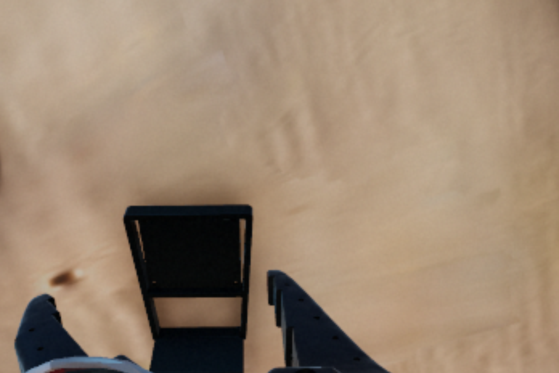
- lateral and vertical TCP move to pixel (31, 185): Left: 8.0 cm, up: 2.3 cm
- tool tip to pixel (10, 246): 9.8 cm
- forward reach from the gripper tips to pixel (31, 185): 3.0 cm
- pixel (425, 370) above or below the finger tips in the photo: Below
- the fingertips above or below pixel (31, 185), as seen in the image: Below
